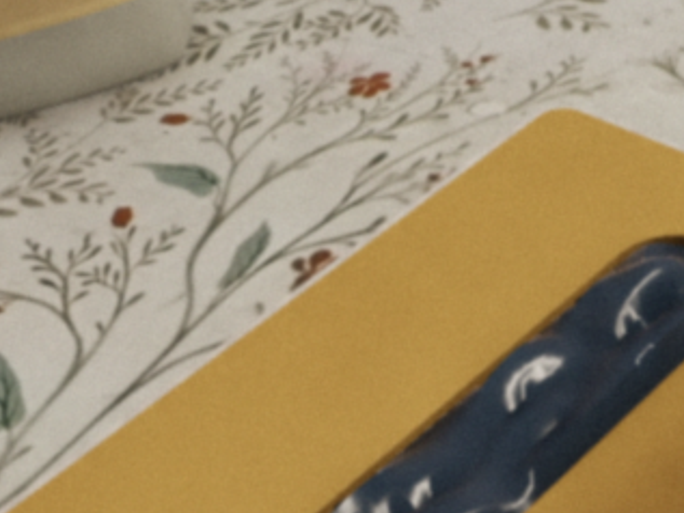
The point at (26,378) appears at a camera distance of 34 centimeters.
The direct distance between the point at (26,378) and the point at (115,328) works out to 3 centimeters.
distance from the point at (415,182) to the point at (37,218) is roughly 11 centimeters
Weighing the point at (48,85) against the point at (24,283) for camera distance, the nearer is the point at (24,283).
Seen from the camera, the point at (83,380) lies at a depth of 34 centimeters.
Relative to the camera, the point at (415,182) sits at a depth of 38 centimeters.
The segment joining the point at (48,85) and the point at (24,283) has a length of 9 centimeters.
